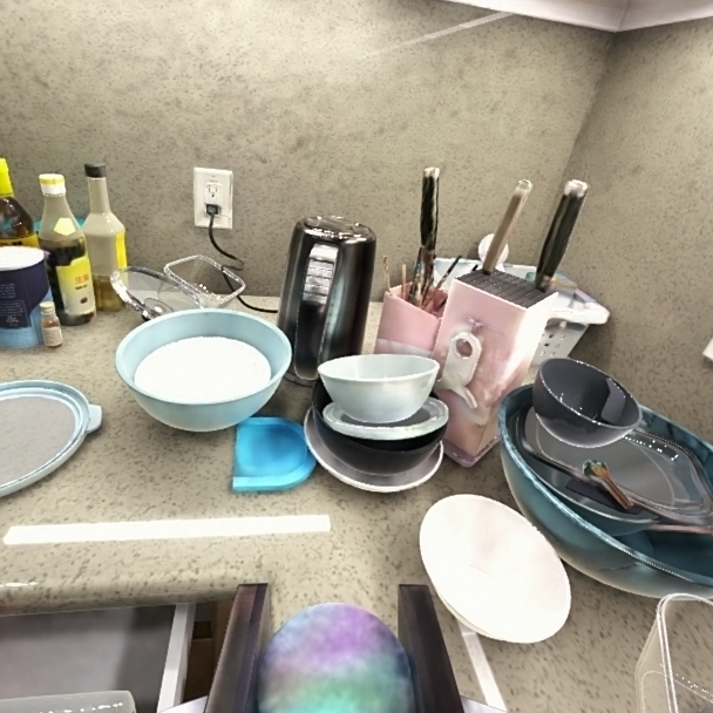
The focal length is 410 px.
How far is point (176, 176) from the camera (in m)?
0.77
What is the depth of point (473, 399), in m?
0.52
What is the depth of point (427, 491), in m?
0.50
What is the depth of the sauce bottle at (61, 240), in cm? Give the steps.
Real span ≈ 25.0 cm
Opposite edges: (45, 174), (82, 324)
Apparent span = √((82 - 45)² + (324 - 174)²) = 154 px
Depth = focal length · real span / apparent span = 410 · 25.0 / 154 = 66.6 cm
